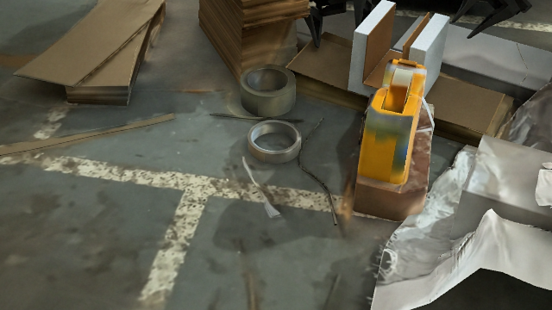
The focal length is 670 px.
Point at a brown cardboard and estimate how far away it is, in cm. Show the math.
Location: (462, 112)
Edge pixels: (427, 94), (495, 113)
Size in pixels = sqrt((495 - 427)^2 + (113 - 94)^2) = 71 px
True size ≈ 12.3 cm
Distance from the camera = focal length * true size / size in pixels = 670 * 12.3 / 71 = 116.1 cm
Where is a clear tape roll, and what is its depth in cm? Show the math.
Location: (295, 151)
Edge pixels: (247, 141), (301, 141)
Size in pixels = 301 - 247 = 54 px
True size ≈ 8.9 cm
Distance from the camera = focal length * true size / size in pixels = 670 * 8.9 / 54 = 110.4 cm
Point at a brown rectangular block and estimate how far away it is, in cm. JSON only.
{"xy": [404, 196], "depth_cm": 98.3}
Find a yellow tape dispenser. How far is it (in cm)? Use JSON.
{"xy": [381, 161], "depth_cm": 96.7}
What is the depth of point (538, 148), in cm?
110.6
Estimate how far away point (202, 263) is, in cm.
95.2
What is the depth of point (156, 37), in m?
1.41
